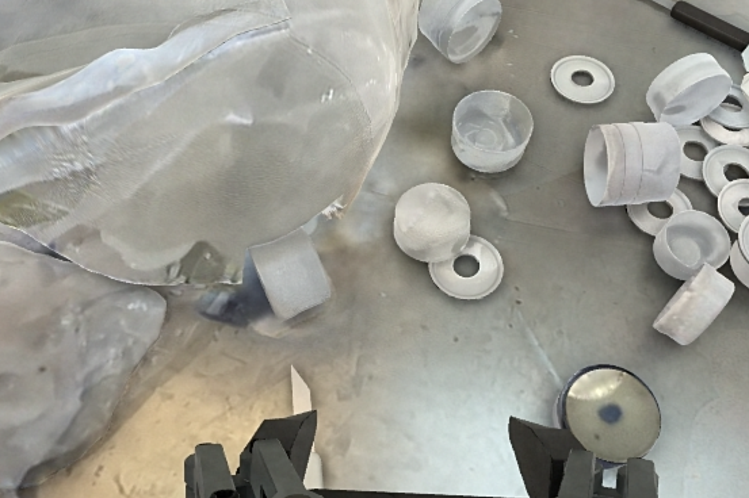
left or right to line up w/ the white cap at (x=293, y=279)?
Left, judging by the image.
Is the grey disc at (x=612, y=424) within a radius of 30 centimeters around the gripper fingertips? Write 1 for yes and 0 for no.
1
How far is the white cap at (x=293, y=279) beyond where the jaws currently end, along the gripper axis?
It's 16.0 centimeters.
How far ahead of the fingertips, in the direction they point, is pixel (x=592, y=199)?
Around 25.3 centimeters to go.
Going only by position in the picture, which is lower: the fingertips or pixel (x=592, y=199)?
In the picture, the fingertips appear lower than pixel (x=592, y=199).
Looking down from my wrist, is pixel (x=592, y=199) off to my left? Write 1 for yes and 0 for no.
0
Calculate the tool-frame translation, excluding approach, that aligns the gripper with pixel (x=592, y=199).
The gripper should go 14.5 centimeters right and 9.2 centimeters up.
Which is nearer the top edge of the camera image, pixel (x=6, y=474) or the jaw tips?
The jaw tips are closer to the top edge than pixel (x=6, y=474).
